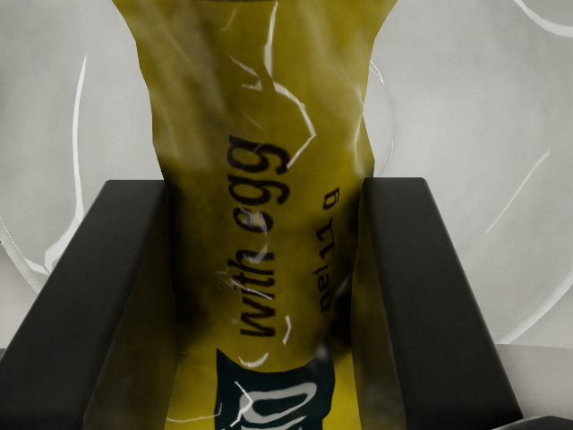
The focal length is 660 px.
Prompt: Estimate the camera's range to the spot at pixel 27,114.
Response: 0.121 m

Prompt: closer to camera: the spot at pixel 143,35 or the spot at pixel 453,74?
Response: the spot at pixel 143,35

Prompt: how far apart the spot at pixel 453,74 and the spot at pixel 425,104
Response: 0.007 m

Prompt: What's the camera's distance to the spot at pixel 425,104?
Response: 0.127 m

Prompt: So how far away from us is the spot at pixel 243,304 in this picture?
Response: 0.067 m

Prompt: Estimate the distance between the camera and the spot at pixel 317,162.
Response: 0.058 m

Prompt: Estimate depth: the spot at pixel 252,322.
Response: 0.067 m

